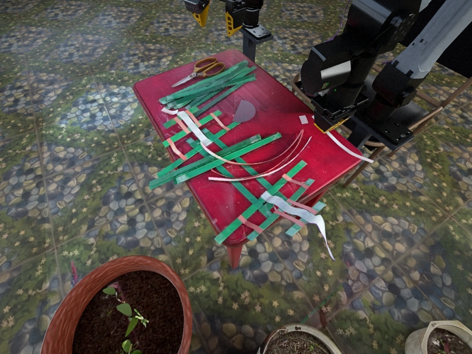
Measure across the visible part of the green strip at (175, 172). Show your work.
Actual span ≈ 16.7 cm
Edges: (149, 184), (214, 156)
Span in the image = √((214 - 149)² + (184 - 156)²) = 71 px
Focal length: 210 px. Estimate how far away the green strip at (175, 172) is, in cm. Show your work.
Depth = focal length × actual span / span in the image = 210 × 16.7 / 71 = 49.4 cm
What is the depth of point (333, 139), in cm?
51.3
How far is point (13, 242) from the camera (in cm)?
91.2
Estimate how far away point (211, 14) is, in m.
2.042
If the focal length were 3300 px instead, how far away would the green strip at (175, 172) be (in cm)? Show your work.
Depth = focal length × actual span / span in the image = 3300 × 16.7 / 71 = 776.2 cm
